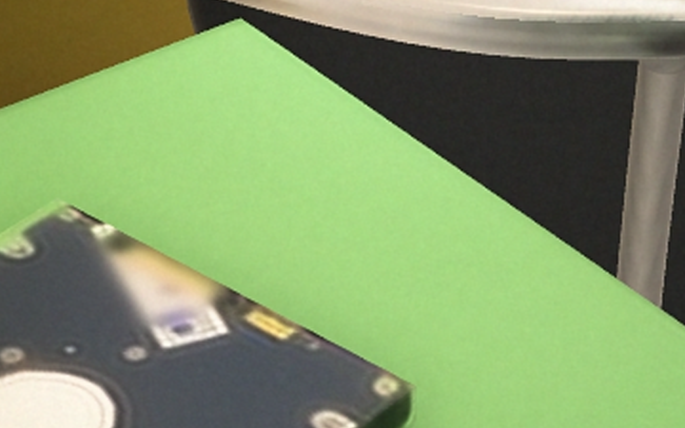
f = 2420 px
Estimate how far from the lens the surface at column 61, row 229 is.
15.3 inches or so.
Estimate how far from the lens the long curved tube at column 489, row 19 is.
23.7 inches or so.
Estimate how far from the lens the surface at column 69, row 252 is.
15.1 inches or so.
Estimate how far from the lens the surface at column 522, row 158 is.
41.1 inches or so.
